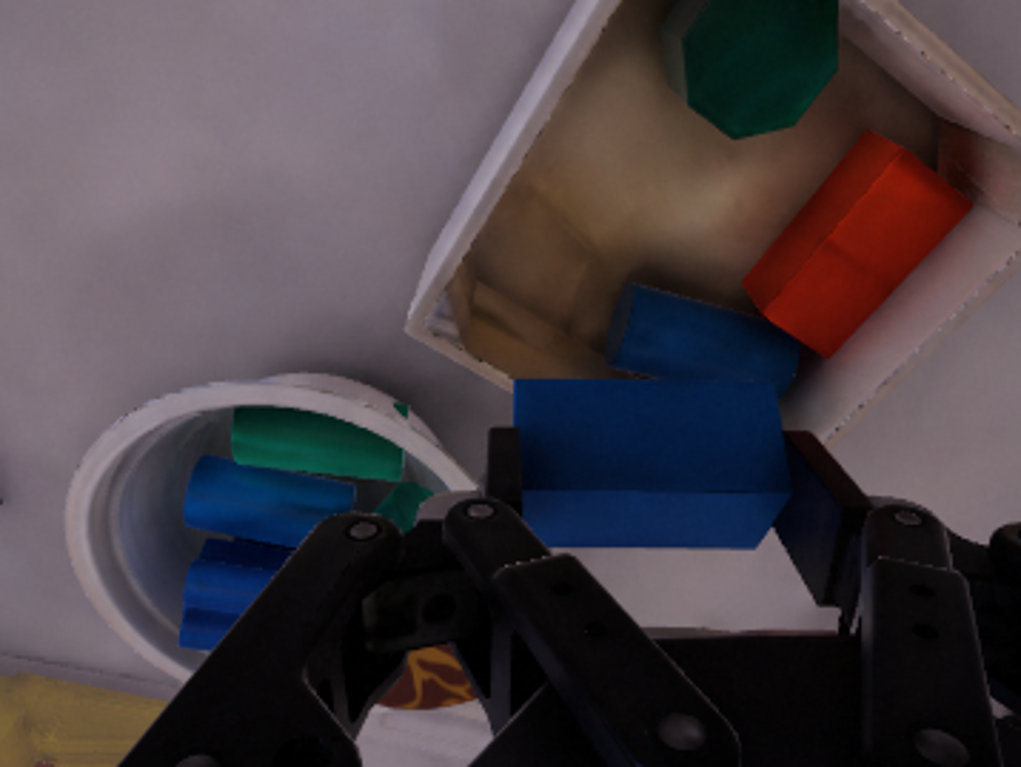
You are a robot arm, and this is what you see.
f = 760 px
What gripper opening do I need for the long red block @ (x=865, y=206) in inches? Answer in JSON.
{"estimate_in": 1.5}
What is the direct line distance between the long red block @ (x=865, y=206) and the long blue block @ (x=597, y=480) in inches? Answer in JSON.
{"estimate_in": 5.3}
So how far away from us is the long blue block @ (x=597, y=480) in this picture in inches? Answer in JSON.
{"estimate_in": 6.3}
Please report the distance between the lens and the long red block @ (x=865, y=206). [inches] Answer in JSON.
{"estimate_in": 8.8}
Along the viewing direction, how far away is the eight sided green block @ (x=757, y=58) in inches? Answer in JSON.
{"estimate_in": 7.6}
